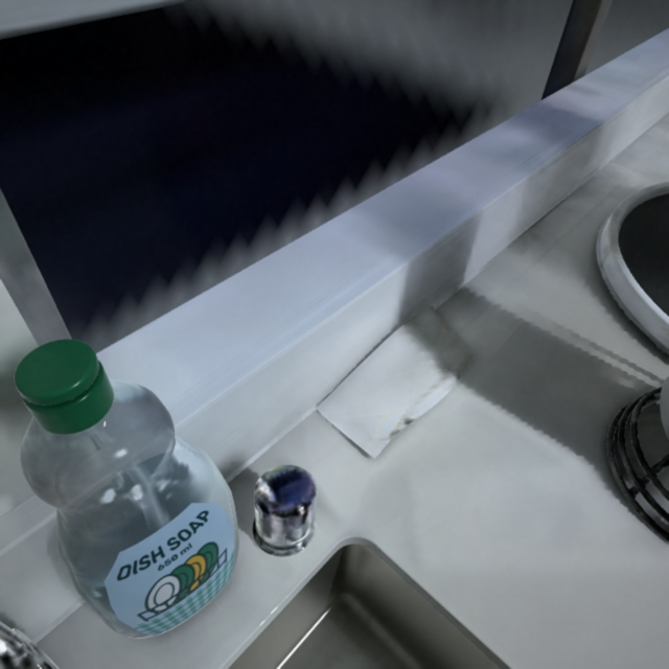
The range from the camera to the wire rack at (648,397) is 17.4 inches.
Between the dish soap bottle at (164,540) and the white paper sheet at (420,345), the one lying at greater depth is the white paper sheet.
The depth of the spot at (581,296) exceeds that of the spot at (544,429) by 5.1 inches.
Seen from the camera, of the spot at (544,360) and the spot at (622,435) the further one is the spot at (544,360).
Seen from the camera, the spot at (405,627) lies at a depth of 17.3 inches.
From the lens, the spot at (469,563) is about 14.6 inches away.
